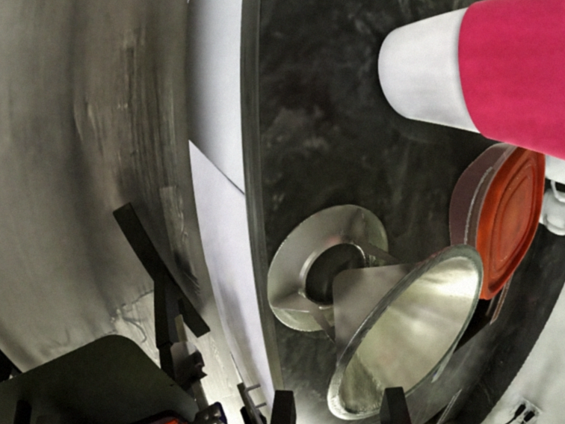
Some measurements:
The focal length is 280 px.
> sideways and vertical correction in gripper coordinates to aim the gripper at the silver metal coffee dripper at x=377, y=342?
Right by 2.9 cm, down by 2.4 cm
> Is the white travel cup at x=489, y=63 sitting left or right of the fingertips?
Right
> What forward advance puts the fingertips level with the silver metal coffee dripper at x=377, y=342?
6.2 cm
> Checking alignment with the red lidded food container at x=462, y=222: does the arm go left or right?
Right
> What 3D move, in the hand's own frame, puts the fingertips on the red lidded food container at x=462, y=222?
Right by 11.4 cm, up by 3.0 cm, forward by 13.8 cm
